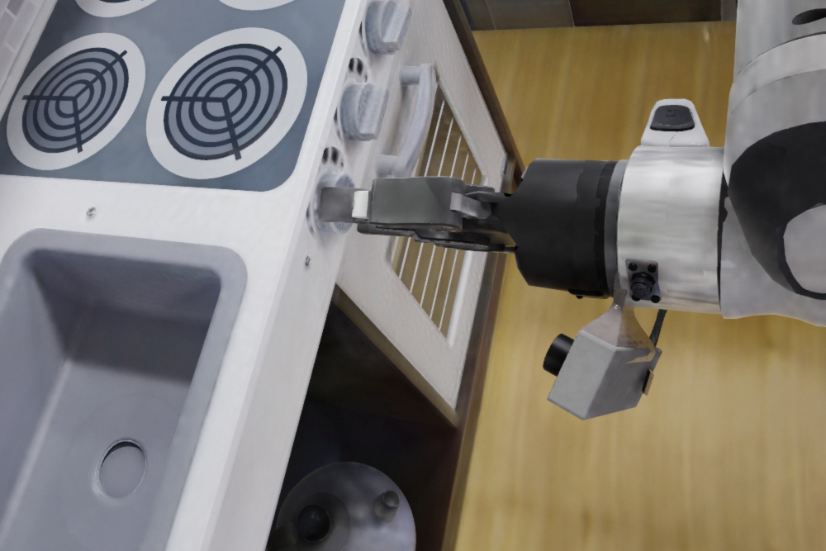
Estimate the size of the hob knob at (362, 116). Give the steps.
True span ~ 3.9 cm
Edge pixels: (359, 140), (368, 83)
Span in pixels = sqrt((368 - 359)**2 + (140 - 83)**2) = 58 px
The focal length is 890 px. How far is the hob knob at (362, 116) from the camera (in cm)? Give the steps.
Depth = focal length * true span / span in pixels = 890 * 3.9 / 58 = 59.8 cm
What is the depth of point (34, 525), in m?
0.56
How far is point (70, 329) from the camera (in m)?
0.62
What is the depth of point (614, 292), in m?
0.47
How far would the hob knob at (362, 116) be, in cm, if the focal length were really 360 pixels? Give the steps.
Depth = focal length * true span / span in pixels = 360 * 3.9 / 58 = 24.2 cm
